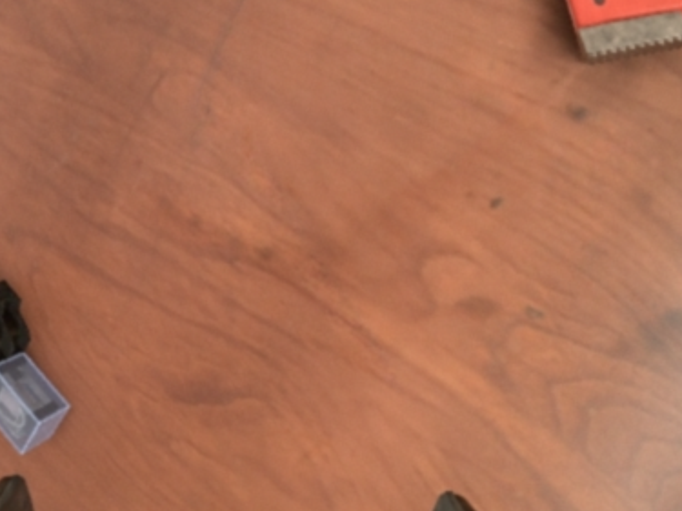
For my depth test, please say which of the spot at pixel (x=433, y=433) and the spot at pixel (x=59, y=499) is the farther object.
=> The spot at pixel (x=59, y=499).
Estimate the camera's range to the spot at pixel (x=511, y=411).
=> 18.0 cm.
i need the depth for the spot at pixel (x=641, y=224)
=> 15.9 cm.
